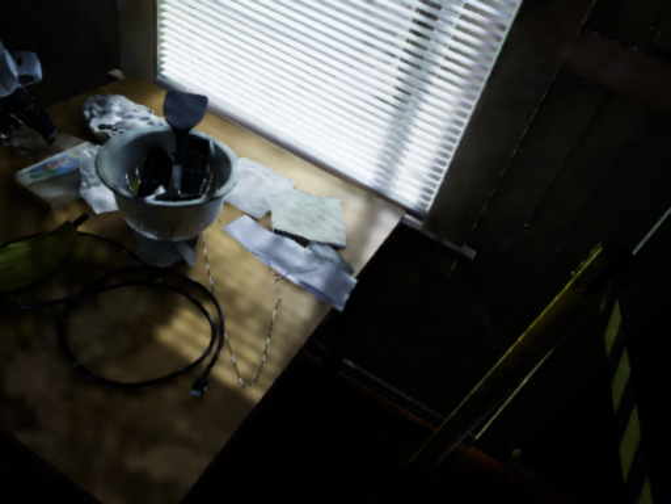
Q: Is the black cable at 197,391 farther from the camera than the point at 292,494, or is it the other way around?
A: point at 292,494
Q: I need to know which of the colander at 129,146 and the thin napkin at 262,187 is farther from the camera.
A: thin napkin
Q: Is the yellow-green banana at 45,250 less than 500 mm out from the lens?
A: No.
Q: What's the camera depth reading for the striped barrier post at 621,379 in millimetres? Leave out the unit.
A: 750
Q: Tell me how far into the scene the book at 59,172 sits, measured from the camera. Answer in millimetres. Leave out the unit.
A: 1074
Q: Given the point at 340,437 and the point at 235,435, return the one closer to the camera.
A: point at 235,435
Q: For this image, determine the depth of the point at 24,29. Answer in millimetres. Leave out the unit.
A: 1682
